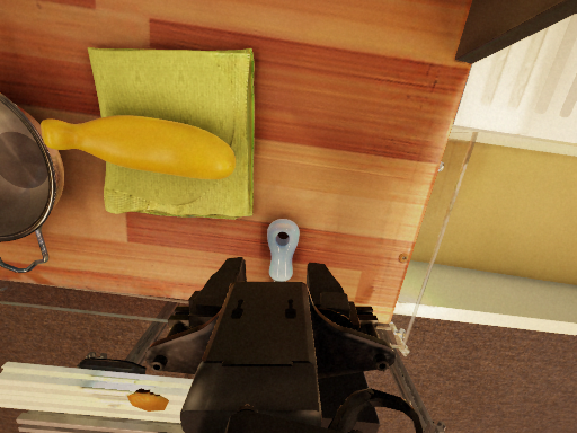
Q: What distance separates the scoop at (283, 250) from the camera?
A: 172 millimeters
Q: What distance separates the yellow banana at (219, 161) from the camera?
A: 131 millimeters
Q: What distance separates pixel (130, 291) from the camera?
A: 205 millimeters
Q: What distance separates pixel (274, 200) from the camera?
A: 182 millimeters
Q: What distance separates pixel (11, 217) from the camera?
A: 173 millimeters
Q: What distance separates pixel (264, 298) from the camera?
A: 81 millimeters
